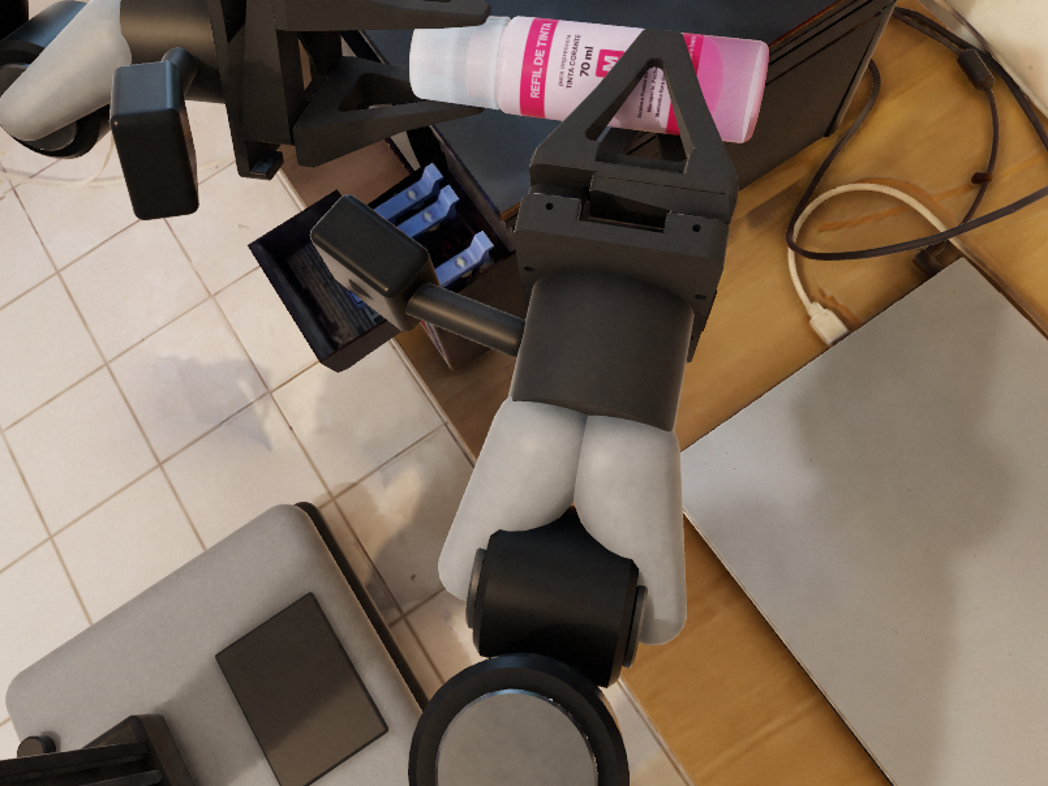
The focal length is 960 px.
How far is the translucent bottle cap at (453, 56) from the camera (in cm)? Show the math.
Actual size ~ 3.5 cm
Edge pixels: (410, 52), (497, 62)
Apparent size = sqrt((497 - 410)**2 + (62 - 52)**2) = 88 px
Depth = focal length * actual size / apparent size = 960 * 3.5 / 88 = 38.2 cm
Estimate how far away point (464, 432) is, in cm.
64.0
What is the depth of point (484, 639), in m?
0.319
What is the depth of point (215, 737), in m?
1.208
